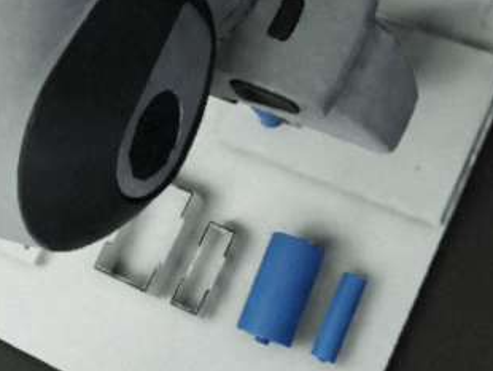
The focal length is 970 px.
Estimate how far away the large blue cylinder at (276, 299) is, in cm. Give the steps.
Real size ≈ 6.2 cm
Opposite edges: (260, 343), (301, 238)
Size in pixels = √((301 − 260)² + (343 − 238)²) = 113 px
Depth = focal length × real size ÷ size in pixels = 970 × 6.2 ÷ 113 = 53.2 cm
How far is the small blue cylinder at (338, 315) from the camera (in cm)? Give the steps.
Real size ≈ 5.1 cm
Opposite edges: (321, 361), (355, 275)
Size in pixels = √((355 − 321)² + (361 − 275)²) = 92 px
Depth = focal length × real size ÷ size in pixels = 970 × 5.1 ÷ 92 = 53.8 cm
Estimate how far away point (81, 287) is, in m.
0.597
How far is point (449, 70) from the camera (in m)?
0.574
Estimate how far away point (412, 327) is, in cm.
55.0
